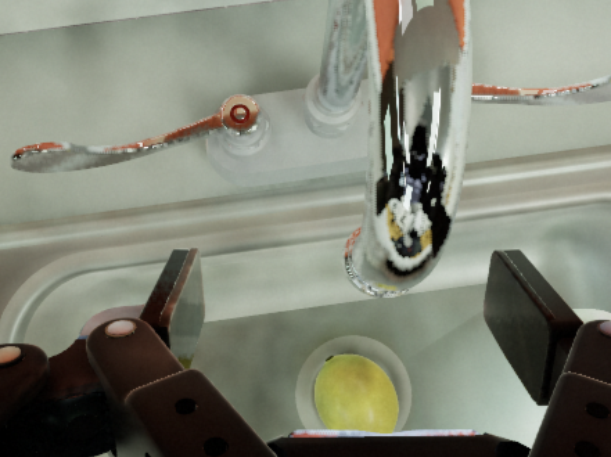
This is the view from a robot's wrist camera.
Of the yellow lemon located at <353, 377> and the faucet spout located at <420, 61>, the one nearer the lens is the faucet spout.
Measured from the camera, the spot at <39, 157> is twenty-four centimetres away.
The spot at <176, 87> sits thirty-five centimetres from the camera.
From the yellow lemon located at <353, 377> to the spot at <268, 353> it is eight centimetres.
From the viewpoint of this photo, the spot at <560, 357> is eleven centimetres away.
